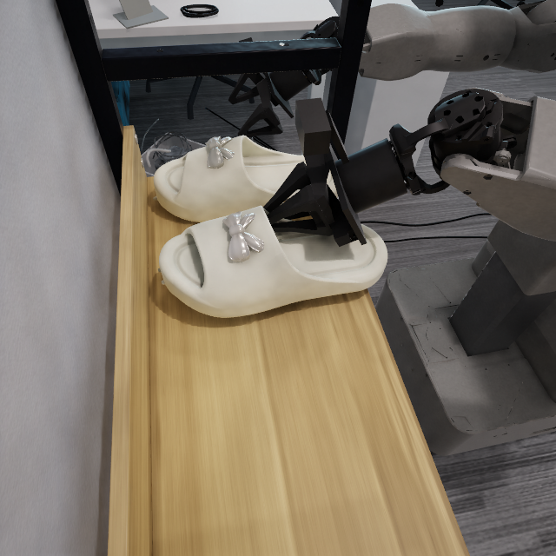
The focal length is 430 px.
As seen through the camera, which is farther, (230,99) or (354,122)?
(354,122)

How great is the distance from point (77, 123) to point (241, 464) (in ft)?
1.177

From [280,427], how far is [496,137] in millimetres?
323

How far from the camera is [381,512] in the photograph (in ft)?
1.165

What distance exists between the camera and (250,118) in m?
0.769

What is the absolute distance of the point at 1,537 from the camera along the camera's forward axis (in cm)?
20.3

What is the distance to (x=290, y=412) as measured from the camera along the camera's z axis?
0.402m

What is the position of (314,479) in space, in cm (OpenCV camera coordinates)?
(3.1, 17.1, 36.8)

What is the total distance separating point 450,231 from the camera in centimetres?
175.3

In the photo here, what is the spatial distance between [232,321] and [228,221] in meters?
0.110

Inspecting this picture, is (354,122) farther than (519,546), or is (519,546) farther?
(354,122)

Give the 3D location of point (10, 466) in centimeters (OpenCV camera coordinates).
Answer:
(-13.5, 9.6, 22.0)

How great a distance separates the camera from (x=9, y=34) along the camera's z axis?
0.289 metres

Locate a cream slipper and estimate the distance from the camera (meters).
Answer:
[259, 259], 0.404 meters

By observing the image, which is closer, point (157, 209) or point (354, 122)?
point (157, 209)

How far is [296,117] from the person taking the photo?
377 millimetres

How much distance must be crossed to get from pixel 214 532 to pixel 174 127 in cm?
204.4

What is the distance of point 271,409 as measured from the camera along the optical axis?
403mm
